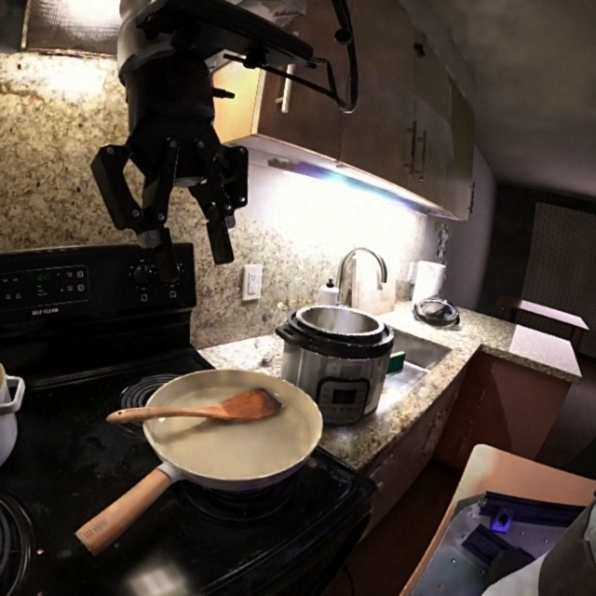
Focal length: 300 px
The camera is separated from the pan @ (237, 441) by 0.427 metres.
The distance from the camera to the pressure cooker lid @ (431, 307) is 1.492 metres.
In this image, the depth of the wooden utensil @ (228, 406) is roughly 0.507 metres.
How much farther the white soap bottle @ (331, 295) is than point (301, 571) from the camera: 0.825 metres.
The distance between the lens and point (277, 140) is 0.561 metres.
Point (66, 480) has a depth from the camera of 0.286 metres.
